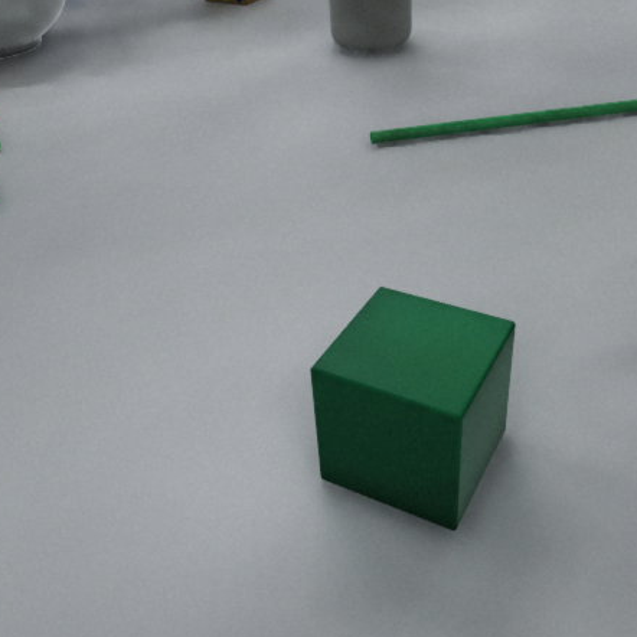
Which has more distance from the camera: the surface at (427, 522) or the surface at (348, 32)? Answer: the surface at (348, 32)
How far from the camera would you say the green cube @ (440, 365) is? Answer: 22.7 cm
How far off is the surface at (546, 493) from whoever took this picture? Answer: 24.8 cm
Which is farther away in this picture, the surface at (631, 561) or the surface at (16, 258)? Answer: the surface at (16, 258)
